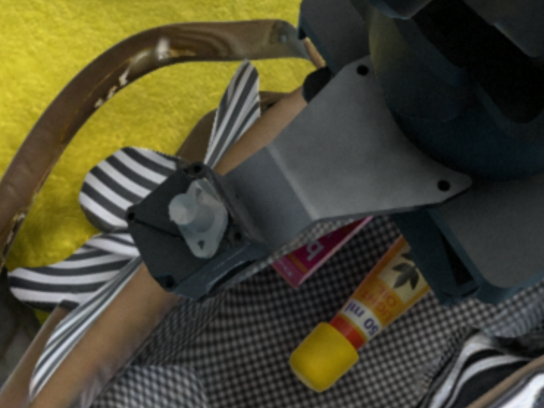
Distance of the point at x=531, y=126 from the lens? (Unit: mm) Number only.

224

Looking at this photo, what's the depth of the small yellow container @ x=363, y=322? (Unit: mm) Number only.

475

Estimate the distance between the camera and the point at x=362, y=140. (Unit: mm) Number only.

278

